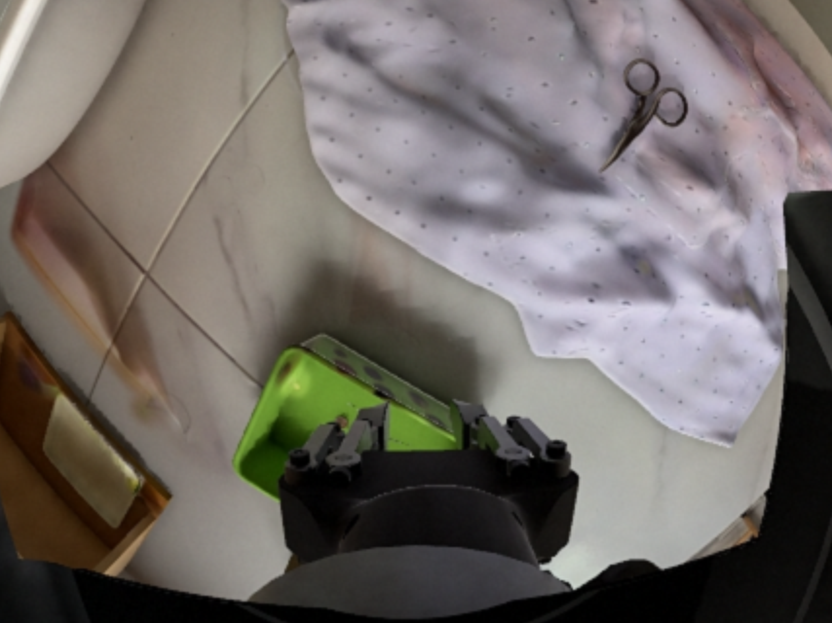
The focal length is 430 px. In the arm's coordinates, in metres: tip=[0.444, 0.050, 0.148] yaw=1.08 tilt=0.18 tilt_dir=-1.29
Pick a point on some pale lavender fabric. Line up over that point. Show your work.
Pale lavender fabric: at (628, 265)
Spot straight below the gripper: (430, 363)
Gap right in the image ≈ 0.127 m
Gap up in the image ≈ 0.075 m
Image right, in the arm's axes = (cos(yaw), sin(yaw)) = (cos(1.08), sin(1.08)) = (0.471, 0.882)
Image up, in the arm's axes = (-sin(yaw), cos(yaw)) = (-0.882, 0.471)
Move = gap right * image right + gap up * image up = 0.127 * (0.471, 0.882) + 0.075 * (-0.882, 0.471) = (-0.006, 0.147) m
New position = tip + move = (0.444, 0.050) + (-0.006, 0.147) = (0.438, 0.197) m
Length of the move = sqrt((-0.006)^2 + 0.147^2) = 0.147 m
Lined up before the move (within 0.02 m)? 0.147 >= 0.02, so no
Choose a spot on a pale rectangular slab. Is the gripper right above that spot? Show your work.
Pale rectangular slab: at (73, 437)
Spot straight below the gripper: (430, 363)
Gap right in the image ≈ -0.392 m
Gap up in the image ≈ -0.097 m
Image right, in the arm's axes = (cos(yaw), sin(yaw)) = (cos(1.08), sin(1.08)) = (0.471, 0.882)
Image up, in the arm's axes = (-sin(yaw), cos(yaw)) = (-0.882, 0.471)
Move = gap right * image right + gap up * image up = -0.392 * (0.471, 0.882) + (-0.097) * (-0.882, 0.471) = (-0.099, -0.391) m
New position = tip + move = (0.444, 0.050) + (-0.099, -0.391) = (0.345, -0.341) m
Length of the move = sqrt((-0.099)^2 + (-0.391)^2) = 0.403 m
Lined up (within 0.02 m)? 0.403 >= 0.02, so no
